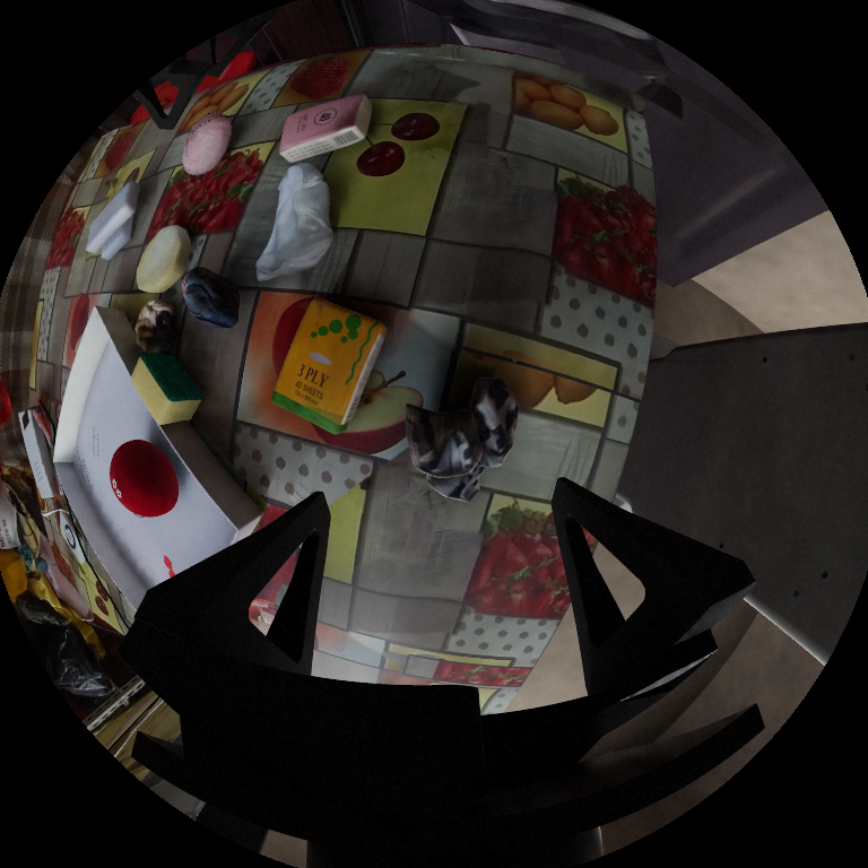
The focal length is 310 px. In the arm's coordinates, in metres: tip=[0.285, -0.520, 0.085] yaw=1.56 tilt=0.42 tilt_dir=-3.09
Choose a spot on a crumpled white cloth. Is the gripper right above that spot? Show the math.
Crumpled white cloth: pixel (312, 234)
Going straight down, the gripper lands at: (441, 468)
Offset right in the picture ≈ -0.085 m
Offset up in the picture ≈ 0.158 m
Picture right, in the arm's axes = (cos(yaw), sin(yaw)) = (cos(1.56), sin(1.56)) = (0.011, 1.000)
Picture up, in the arm's axes = (-sin(yaw), cos(yaw)) = (-1.000, 0.011)
Move = offset right × picture right + offset up × picture up = -0.085 × (0.011, 1.000) + 0.158 × (-1.000, 0.011) = (-0.159, -0.083) m
New position = tip + move = (0.285, -0.520) + (-0.159, -0.083) = (0.126, -0.603) m
Length of the move = √((-0.159)² + (-0.083)²) = 0.179 m
Lined up (within 0.02 m)? 0.179 ≥ 0.02, so no
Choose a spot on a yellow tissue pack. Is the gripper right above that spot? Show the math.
Yellow tissue pack: pixel (320, 367)
Going straight down, the gripper lands at: (441, 468)
Offset right in the picture ≈ -0.073 m
Offset up in the picture ≈ 0.058 m
Picture right, in the arm's axes = (cos(yaw), sin(yaw)) = (cos(1.56), sin(1.56)) = (0.011, 1.000)
Picture up, in the arm's axes = (-sin(yaw), cos(yaw)) = (-1.000, 0.011)
Move = offset right × picture right + offset up × picture up = -0.073 × (0.011, 1.000) + 0.058 × (-1.000, 0.011) = (-0.059, -0.072) m
New position = tip + move = (0.285, -0.520) + (-0.059, -0.072) = (0.226, -0.592) m
Length of the move = √((-0.059)² + (-0.072)²) = 0.093 m
Lined up (within 0.02 m)? 0.093 ≥ 0.02, so no
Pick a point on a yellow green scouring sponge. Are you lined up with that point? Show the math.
Yellow green scouring sponge: pixel (154, 371)
Going straight down, the gripper lands at: (441, 468)
Offset right in the picture ≈ -0.214 m
Offset up in the picture ≈ 0.072 m
Picture right, in the arm's axes = (cos(yaw), sin(yaw)) = (cos(1.56), sin(1.56)) = (0.011, 1.000)
Picture up, in the arm's axes = (-sin(yaw), cos(yaw)) = (-1.000, 0.011)
Move = offset right × picture right + offset up × picture up = -0.214 × (0.011, 1.000) + 0.072 × (-1.000, 0.011) = (-0.074, -0.213) m
New position = tip + move = (0.285, -0.520) + (-0.074, -0.213) = (0.211, -0.733) m
Length of the move = √((-0.074)² + (-0.213)²) = 0.225 m
Lined up (within 0.02 m)? 0.225 ≥ 0.02, so no
